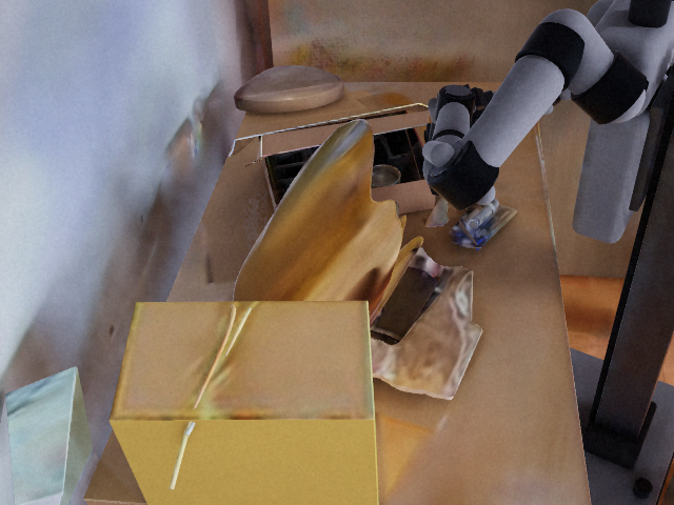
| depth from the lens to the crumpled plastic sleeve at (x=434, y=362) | 1.39 metres |
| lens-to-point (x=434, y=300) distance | 1.53 metres |
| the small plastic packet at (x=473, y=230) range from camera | 1.64 metres |
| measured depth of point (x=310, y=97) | 2.05 metres |
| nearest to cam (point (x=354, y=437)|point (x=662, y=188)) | point (x=354, y=437) |
